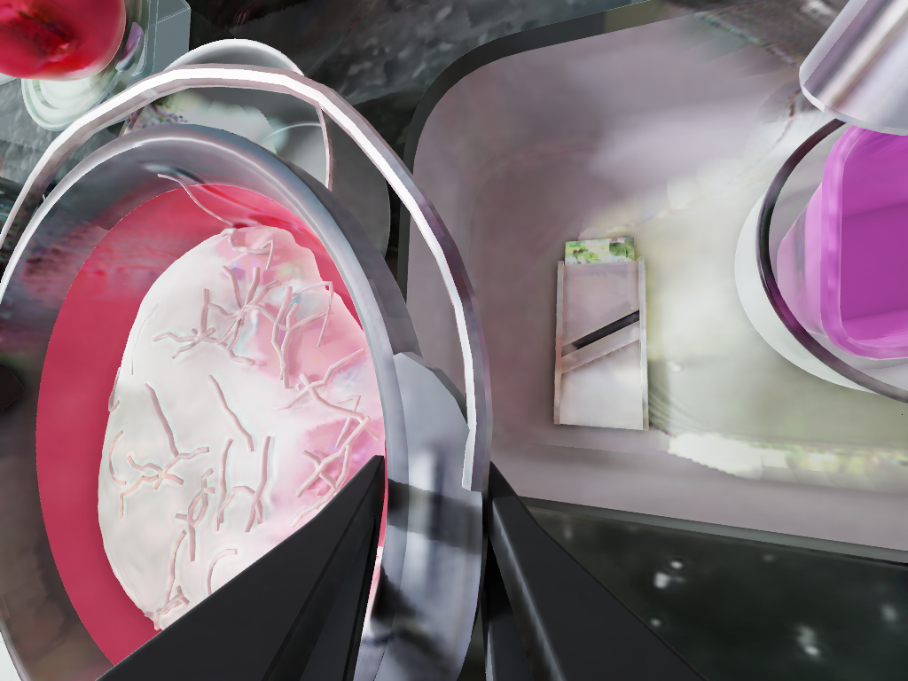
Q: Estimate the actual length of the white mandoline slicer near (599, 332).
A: 19.4 centimetres
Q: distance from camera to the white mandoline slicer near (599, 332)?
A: 39.4 centimetres
